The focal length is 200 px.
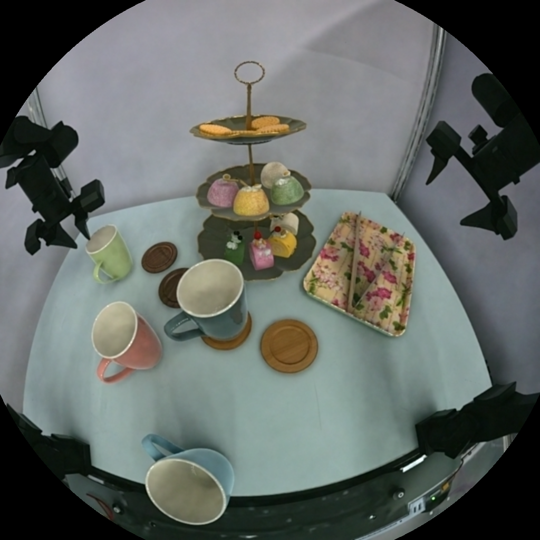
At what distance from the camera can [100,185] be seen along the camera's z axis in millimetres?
244

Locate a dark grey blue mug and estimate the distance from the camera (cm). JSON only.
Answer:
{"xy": [218, 285], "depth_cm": 29.9}

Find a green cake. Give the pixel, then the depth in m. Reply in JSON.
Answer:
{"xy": [282, 195], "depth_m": 0.309}

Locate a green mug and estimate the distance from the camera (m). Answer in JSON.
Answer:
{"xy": [100, 246], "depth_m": 0.347}

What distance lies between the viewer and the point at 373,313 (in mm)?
340

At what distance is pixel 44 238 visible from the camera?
0.635 feet

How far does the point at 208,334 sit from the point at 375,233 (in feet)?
1.50

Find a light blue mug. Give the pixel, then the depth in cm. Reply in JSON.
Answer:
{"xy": [182, 483], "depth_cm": 13.9}

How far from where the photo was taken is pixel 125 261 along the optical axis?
0.36 metres

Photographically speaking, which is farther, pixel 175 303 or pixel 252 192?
pixel 175 303

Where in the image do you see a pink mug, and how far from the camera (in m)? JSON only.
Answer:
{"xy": [117, 327], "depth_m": 0.252}

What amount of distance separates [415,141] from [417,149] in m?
0.03

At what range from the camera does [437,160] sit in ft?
0.58

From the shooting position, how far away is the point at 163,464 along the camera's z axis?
0.13 metres

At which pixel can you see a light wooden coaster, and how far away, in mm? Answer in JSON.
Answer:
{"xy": [279, 349], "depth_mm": 300}

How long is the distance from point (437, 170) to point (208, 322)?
361 mm

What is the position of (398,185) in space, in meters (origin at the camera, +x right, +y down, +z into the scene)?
(0.471, -0.307, 0.601)

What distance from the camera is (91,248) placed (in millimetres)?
316

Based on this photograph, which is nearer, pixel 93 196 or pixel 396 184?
pixel 93 196

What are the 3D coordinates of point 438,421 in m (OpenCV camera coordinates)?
(0.253, 0.227, 0.171)

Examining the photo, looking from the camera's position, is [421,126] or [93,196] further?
[421,126]

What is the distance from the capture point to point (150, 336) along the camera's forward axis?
0.790 ft

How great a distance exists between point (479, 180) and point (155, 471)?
512 millimetres
